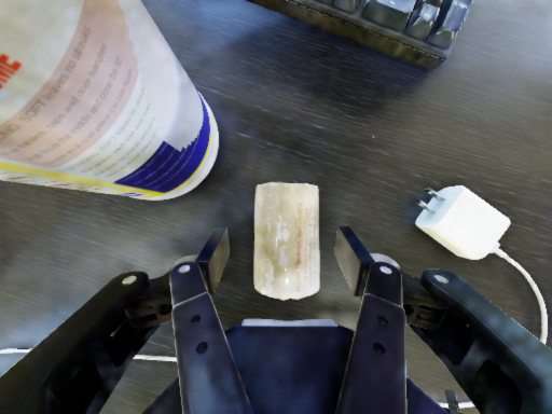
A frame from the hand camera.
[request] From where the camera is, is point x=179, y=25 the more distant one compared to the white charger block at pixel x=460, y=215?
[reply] yes
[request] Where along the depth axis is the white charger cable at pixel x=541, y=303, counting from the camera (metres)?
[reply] 0.156
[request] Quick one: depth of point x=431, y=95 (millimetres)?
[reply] 173
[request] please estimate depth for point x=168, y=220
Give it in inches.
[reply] 6.7
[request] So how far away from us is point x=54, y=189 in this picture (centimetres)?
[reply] 17.1
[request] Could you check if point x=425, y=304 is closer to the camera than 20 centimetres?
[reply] yes
